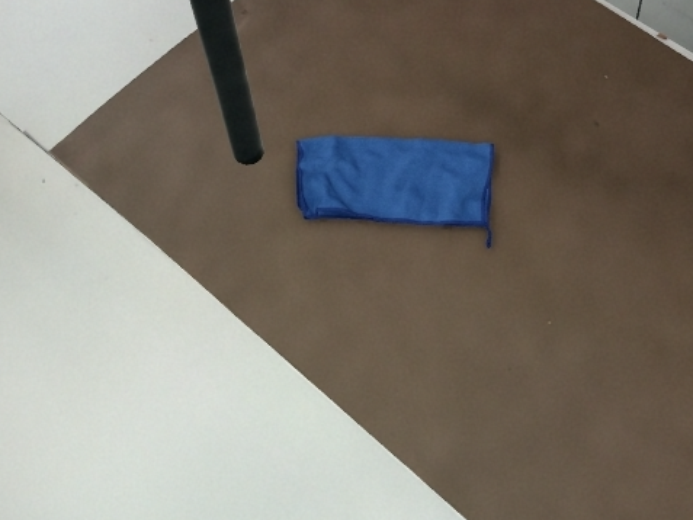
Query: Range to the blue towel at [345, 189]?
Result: 1.32 m
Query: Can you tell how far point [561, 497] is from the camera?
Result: 1.12 m
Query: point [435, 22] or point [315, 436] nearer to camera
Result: point [315, 436]
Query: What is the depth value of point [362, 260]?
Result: 1.28 m
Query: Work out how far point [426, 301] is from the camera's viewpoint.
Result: 1.25 m
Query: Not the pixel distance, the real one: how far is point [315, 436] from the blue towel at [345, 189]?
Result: 0.37 m
